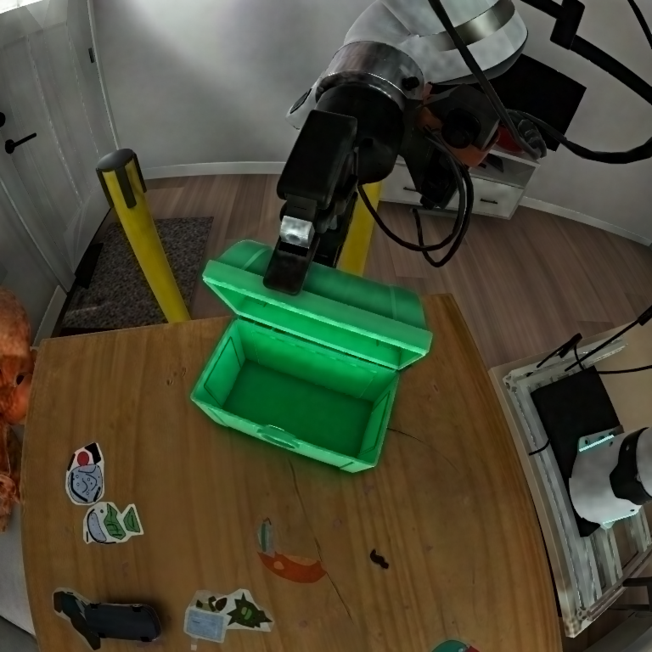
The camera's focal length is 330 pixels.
measured depth of the spot at pixel [144, 188]: 50.8 centimetres.
distance camera to the green box seen at [274, 362]: 28.8 centimetres.
the green box seen at [274, 362] ↔ the spot at pixel [497, 59] distance: 32.4 centimetres.
